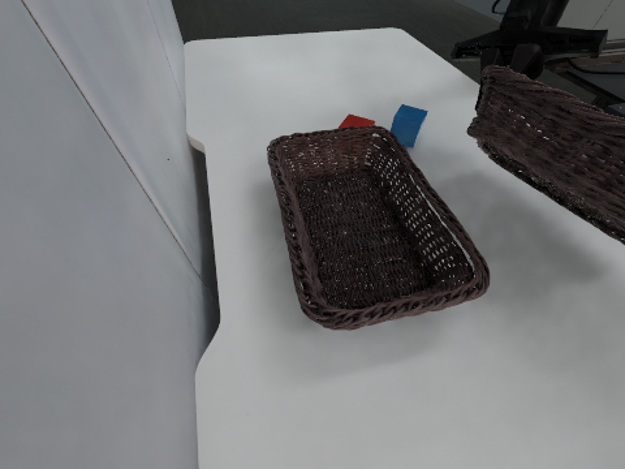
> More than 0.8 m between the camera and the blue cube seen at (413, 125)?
No
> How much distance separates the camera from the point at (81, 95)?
0.19 m
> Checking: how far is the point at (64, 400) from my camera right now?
0.11 m
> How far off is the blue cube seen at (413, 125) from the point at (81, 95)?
0.46 m
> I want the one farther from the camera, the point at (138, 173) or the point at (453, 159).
The point at (453, 159)
